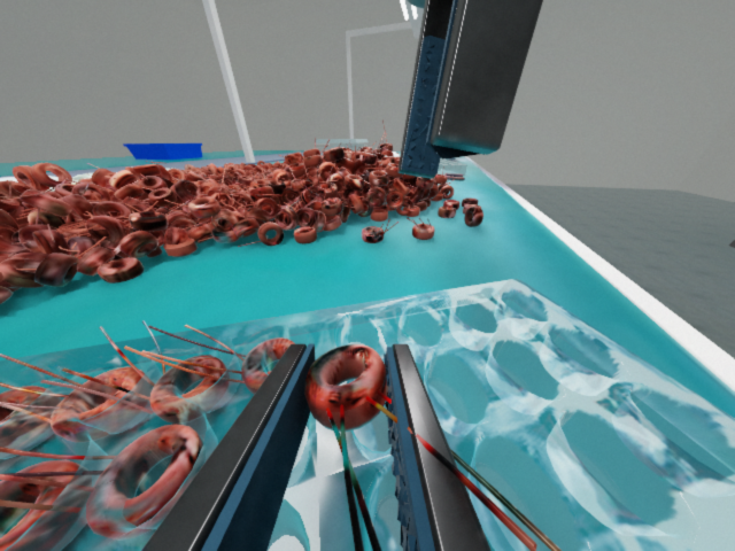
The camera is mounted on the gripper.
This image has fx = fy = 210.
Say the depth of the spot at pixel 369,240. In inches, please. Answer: 9.6
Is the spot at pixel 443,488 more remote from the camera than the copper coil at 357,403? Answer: No
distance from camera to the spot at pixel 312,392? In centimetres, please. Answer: 6.1
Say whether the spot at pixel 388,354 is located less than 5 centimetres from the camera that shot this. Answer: No
